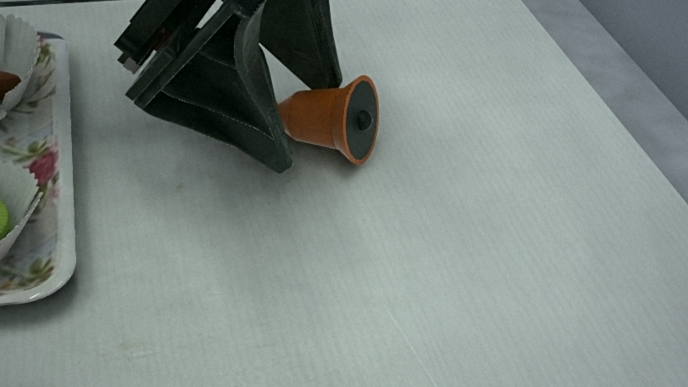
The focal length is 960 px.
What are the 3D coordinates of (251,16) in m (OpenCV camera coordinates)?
(-0.036, -0.069, 0.374)

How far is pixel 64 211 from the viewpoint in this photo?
43.0 centimetres

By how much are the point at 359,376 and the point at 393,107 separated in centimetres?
19.6

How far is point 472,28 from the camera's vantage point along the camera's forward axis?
0.616m

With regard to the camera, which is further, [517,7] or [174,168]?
[517,7]

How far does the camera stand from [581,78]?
0.579 meters

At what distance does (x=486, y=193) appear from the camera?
487 mm

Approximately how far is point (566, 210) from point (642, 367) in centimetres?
10.2

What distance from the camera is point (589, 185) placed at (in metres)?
0.498

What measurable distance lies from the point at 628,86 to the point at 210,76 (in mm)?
272

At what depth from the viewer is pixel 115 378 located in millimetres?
380

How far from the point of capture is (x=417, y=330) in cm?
41.1

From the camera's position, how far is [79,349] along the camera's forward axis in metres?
0.390

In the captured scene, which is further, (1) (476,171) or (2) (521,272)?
(1) (476,171)

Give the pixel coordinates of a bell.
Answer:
(356, 103)

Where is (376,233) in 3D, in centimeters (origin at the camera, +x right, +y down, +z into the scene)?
(1.6, 1.9, 45.7)

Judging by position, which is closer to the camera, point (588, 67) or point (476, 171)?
point (476, 171)

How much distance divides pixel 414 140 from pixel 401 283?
110mm
